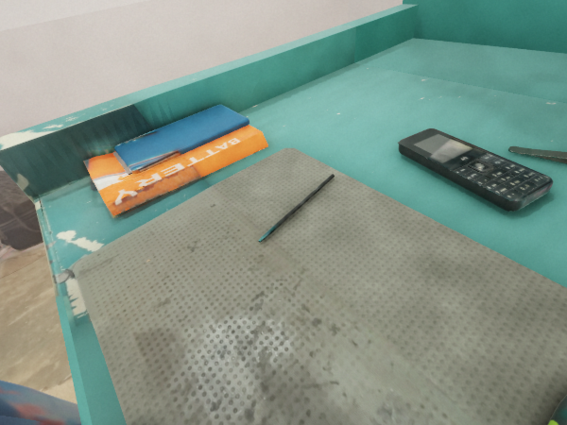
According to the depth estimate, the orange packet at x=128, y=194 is 0.29 m from the camera.
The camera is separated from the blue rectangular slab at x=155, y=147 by 0.34 m.
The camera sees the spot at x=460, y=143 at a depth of 0.29 m.
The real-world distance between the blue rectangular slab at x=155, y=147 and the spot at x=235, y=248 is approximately 0.19 m.
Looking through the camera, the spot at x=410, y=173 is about 0.29 m away.
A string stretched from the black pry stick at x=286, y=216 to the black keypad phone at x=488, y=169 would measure 0.18 m.
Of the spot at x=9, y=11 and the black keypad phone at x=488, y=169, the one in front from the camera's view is the black keypad phone at x=488, y=169.
